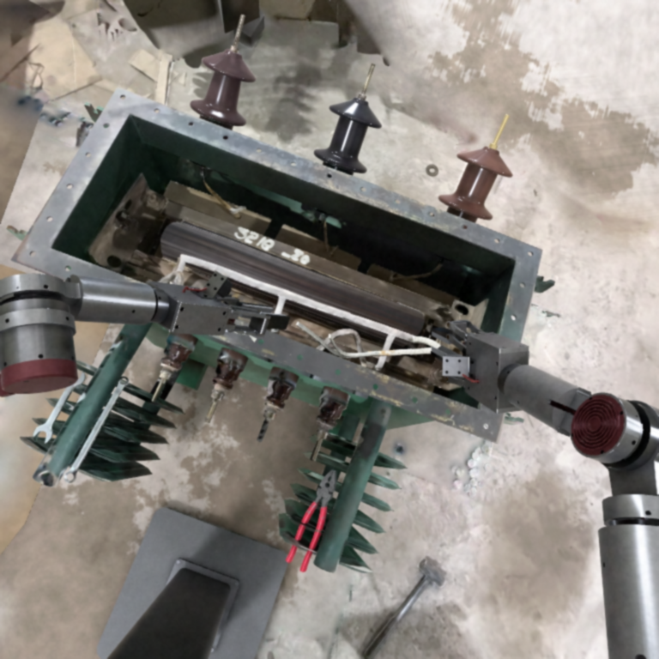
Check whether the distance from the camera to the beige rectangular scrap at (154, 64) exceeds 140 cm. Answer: Yep.
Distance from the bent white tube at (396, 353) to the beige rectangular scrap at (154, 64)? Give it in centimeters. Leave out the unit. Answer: 158.6
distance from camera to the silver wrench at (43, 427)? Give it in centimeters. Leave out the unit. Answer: 100.7
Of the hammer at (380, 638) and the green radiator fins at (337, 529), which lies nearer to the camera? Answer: green radiator fins
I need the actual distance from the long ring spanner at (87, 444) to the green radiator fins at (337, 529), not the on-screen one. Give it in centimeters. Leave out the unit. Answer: 51.2
